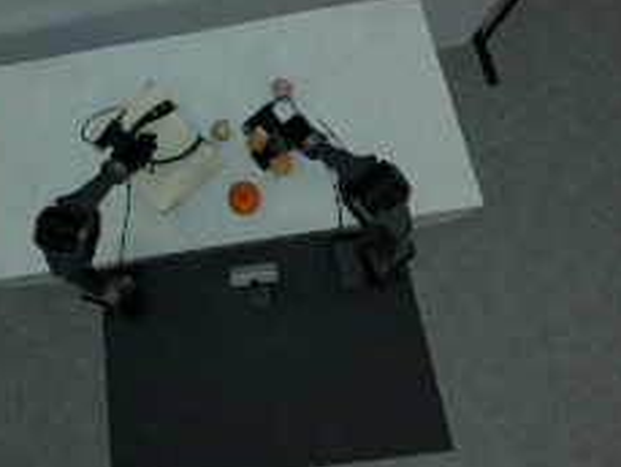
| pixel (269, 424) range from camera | 3.9 feet. |
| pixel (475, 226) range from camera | 7.0 feet. |
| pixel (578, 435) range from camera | 6.7 feet. |
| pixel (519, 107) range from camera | 7.2 feet. |
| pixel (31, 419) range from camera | 6.3 feet. |
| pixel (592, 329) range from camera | 6.9 feet. |
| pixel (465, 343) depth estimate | 6.8 feet. |
